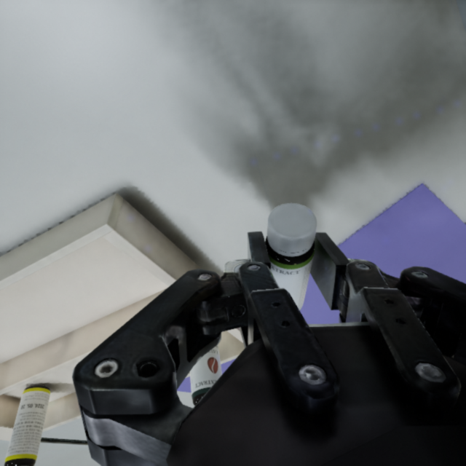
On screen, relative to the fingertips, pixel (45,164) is higher.
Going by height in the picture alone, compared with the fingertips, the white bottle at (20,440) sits lower.
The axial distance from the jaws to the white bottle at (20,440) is 4.9 centimeters.
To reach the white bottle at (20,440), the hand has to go left.
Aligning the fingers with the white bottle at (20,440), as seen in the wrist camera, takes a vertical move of 19.6 centimeters down.
